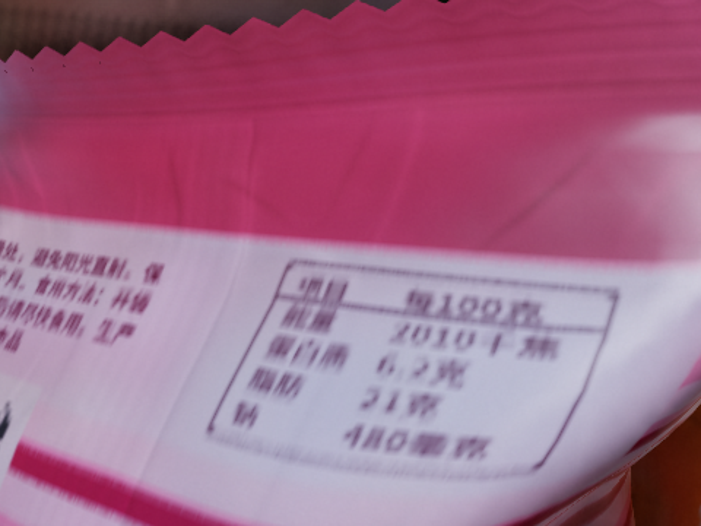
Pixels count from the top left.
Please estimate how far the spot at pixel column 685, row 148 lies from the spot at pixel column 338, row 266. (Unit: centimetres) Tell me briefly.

Somewhere around 3.1 cm.

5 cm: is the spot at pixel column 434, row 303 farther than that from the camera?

Yes

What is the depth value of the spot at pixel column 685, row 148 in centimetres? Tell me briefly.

Estimated at 8.4 cm.

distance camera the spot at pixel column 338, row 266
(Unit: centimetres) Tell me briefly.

Around 9.5 cm.

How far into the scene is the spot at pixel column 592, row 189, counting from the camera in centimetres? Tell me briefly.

8.5 cm.

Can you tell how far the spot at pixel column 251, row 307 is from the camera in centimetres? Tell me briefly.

About 9.7 cm from the camera.

